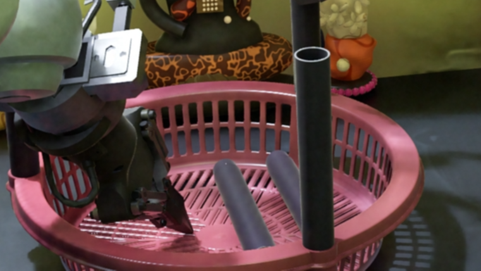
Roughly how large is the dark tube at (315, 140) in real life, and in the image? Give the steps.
True size ≈ 14.4 cm
Edge pixels: (311, 47), (320, 250)
Apparent size = √((320 - 311)² + (250 - 47)²) = 203 px
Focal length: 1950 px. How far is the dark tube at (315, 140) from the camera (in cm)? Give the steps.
Depth = focal length × true size / apparent size = 1950 × 14.4 / 203 = 138.3 cm
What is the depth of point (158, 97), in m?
1.593
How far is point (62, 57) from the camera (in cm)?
126.7
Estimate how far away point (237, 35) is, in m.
1.705
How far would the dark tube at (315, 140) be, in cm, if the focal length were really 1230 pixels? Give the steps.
Depth = focal length × true size / apparent size = 1230 × 14.4 / 203 = 87.3 cm
